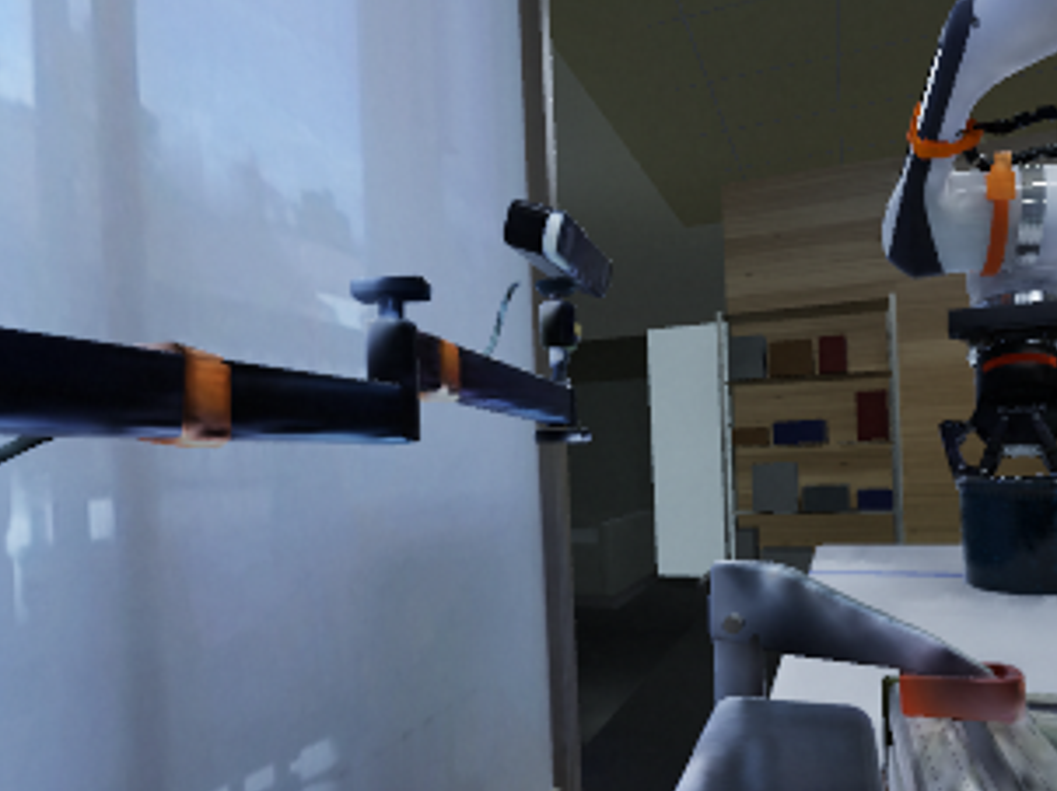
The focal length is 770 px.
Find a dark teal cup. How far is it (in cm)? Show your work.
Position in the image: (1051, 516)
Endpoints: (1029, 476), (1029, 594)
Apparent span = 594 - 476 = 118 px
Actual span: about 9.3 cm
Distance from the camera = focal length * actual span / apparent span = 770 * 9.3 / 118 = 60.7 cm
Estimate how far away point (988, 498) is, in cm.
62.2
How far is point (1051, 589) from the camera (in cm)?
59.8
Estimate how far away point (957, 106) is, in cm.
65.0
